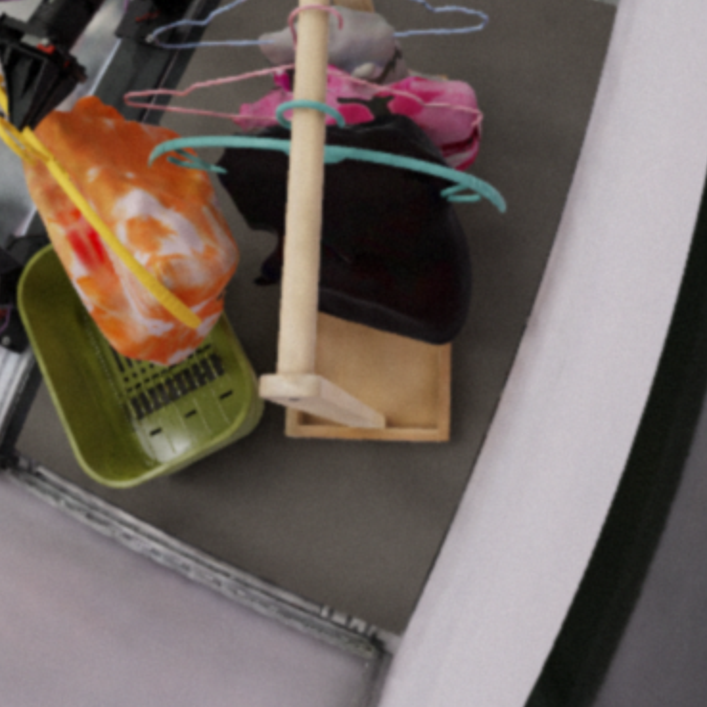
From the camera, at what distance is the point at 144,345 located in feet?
2.82

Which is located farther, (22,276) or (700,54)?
(22,276)

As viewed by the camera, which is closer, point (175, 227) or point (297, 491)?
point (175, 227)

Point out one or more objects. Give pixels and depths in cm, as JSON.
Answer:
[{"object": "yellow hanger", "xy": [156, 292], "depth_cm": 67.6}, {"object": "teal hanger", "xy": [479, 186], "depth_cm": 71.0}, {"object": "wooden clothes rack", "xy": [380, 374], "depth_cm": 112.6}, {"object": "green plastic basket", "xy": [79, 393], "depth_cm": 107.5}]

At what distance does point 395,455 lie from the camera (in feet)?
3.65

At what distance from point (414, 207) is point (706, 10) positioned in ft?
1.66

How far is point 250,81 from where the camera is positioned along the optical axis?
4.050 feet

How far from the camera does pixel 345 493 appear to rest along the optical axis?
1112mm

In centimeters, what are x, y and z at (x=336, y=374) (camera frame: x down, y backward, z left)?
(3.2, -113.4, 2.6)

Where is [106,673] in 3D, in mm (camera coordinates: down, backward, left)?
(333, -692, 243)

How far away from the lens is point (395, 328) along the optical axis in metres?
0.95

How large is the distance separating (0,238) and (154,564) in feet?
2.12

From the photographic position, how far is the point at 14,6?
1340mm

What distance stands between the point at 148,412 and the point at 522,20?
0.92 metres

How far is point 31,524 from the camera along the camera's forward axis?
1062mm

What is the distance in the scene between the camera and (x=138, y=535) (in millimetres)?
1178

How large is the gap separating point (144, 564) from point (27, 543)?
0.733ft

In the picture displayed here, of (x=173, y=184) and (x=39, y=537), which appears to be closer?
(x=173, y=184)
